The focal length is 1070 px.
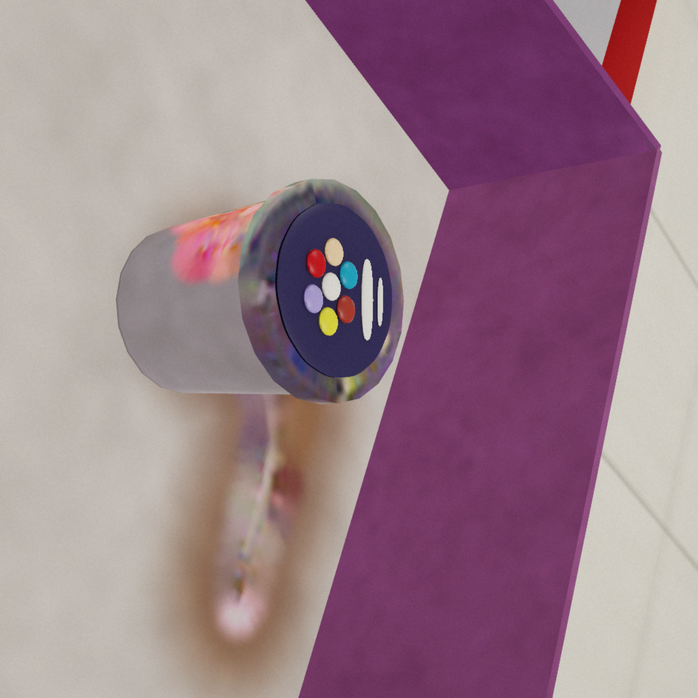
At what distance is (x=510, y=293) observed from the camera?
12.21 inches

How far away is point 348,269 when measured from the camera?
229 mm

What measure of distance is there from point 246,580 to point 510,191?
145 mm

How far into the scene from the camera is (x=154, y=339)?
0.237 m

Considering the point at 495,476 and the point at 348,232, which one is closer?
the point at 348,232

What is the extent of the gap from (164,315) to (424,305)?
11.6 cm

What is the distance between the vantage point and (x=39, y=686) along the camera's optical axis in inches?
8.78

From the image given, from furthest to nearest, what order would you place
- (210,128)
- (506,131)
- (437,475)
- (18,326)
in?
(506,131) → (437,475) → (210,128) → (18,326)

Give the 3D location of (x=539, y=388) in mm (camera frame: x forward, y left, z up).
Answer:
(286, -51, -10)

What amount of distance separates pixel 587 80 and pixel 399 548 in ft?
0.447

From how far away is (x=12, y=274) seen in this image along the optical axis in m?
0.224

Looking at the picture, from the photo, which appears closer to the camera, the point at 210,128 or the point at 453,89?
the point at 210,128

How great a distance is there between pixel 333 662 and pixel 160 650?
0.174 feet

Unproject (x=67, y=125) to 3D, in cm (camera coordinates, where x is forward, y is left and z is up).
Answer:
(23.7, 6.2, 4.9)

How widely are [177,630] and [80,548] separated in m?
0.035

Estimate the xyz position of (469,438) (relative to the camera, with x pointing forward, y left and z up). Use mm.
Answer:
(292, -33, -24)

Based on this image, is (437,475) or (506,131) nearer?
(437,475)

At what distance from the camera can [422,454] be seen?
0.299m

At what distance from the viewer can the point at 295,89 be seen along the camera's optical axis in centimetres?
29.6

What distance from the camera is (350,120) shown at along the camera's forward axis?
1.029 feet

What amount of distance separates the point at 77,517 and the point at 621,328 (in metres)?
0.145

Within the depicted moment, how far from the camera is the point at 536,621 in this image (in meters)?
0.252

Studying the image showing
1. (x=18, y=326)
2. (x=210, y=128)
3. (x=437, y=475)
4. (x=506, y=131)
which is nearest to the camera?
(x=18, y=326)
